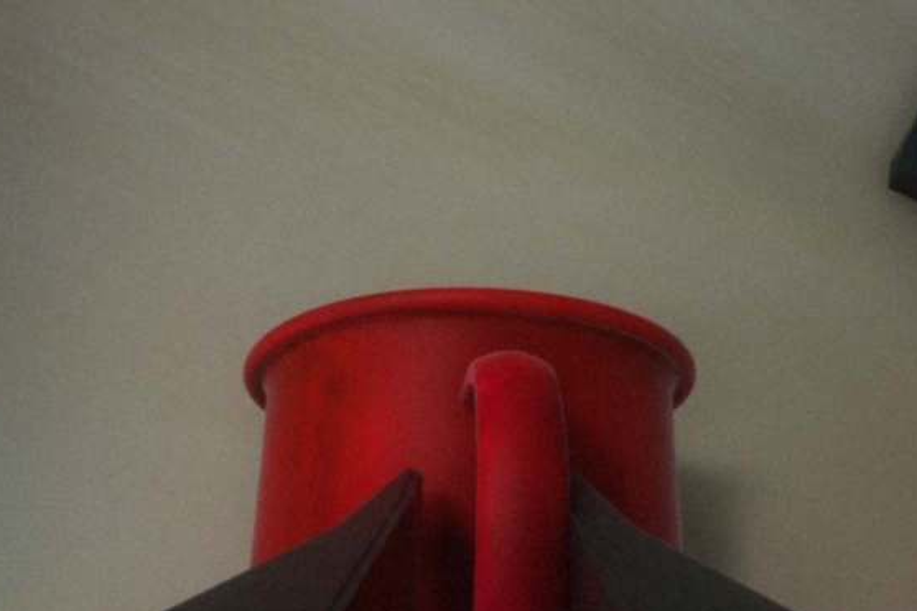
[request] In the wrist camera image, what side-to-side and up-down translation aligns the tool tip with the spot at column 700, row 244 (inches)? Roughly is fine.
[reply] Move 2 in to the right and 2 in up.
[request] In the wrist camera image, what side-to-side and up-down translation aligns the tool tip with the spot at column 609, row 195 (inches)? Roughly is fine.
[reply] Move 1 in to the right and 2 in up.
[request] Whether the spot at column 366, row 371 is to the gripper's right. Yes or no?
[reply] no
[request] how far forward along the tool axis is the spot at column 609, row 195 relative to the finger tips
In inches, please. Roughly is fine.
[reply] Close to 5 in.
[request] up or down in the picture so the gripper points at the spot at column 366, row 371
[reply] Up, in the camera frame.
[request] Approach-axis distance from fingertips to the spot at column 700, row 244, please. In inches, please. Roughly is fine.
[reply] Approximately 5 in.
